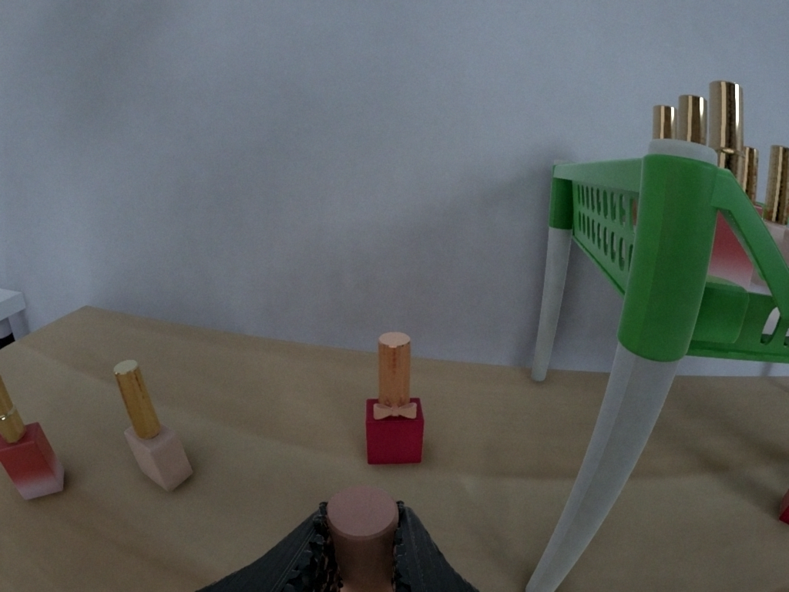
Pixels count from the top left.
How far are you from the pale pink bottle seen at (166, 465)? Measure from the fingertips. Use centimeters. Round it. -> 14 centimeters
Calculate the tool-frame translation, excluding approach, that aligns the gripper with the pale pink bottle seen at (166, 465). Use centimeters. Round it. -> left by 11 centimeters, down by 5 centimeters
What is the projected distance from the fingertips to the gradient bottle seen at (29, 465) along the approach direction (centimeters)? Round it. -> 3 centimeters
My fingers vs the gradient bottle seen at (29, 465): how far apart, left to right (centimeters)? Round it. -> left by 20 centimeters
